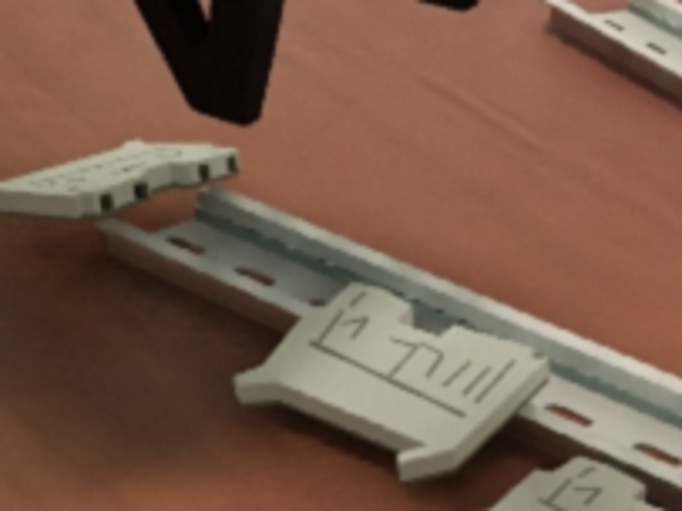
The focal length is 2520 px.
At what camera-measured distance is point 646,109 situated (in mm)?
623

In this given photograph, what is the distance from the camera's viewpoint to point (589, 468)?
1.412 feet

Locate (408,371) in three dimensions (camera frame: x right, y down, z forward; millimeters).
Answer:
(12, 21, 448)

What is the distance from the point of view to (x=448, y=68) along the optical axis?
2.098ft

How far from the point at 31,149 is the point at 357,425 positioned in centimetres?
15.4

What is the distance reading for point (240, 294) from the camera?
487mm

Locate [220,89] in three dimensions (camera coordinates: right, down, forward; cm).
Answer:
(-2.0, -2.8, 42.3)

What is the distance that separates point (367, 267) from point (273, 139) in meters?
0.088

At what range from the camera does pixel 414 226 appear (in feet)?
1.778

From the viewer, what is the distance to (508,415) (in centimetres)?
44.1

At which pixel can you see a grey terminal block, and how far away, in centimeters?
[72,186], 51.2 centimeters

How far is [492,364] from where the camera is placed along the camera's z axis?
446 mm

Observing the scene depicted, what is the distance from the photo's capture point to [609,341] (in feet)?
1.627
